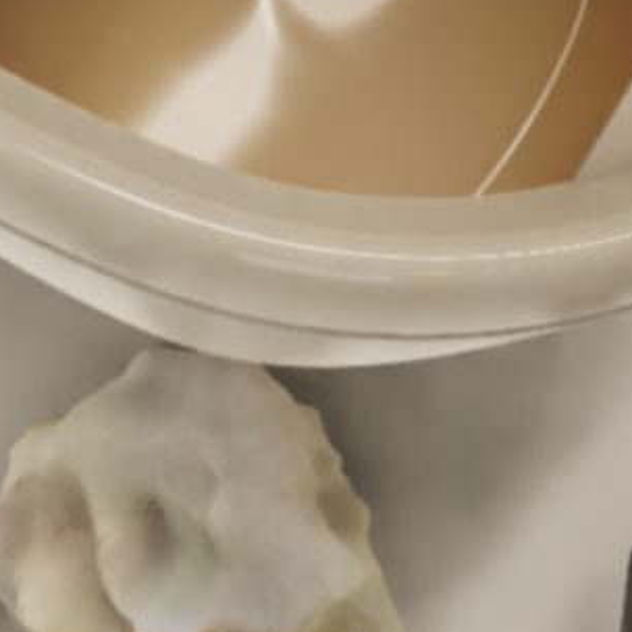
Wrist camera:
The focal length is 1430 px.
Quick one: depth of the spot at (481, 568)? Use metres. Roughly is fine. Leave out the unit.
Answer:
0.23
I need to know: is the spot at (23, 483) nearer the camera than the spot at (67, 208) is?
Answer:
No
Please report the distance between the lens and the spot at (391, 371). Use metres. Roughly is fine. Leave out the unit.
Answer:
0.23
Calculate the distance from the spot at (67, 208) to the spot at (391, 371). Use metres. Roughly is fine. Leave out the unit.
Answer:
0.14
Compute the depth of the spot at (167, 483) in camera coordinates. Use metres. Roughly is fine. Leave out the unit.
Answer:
0.18
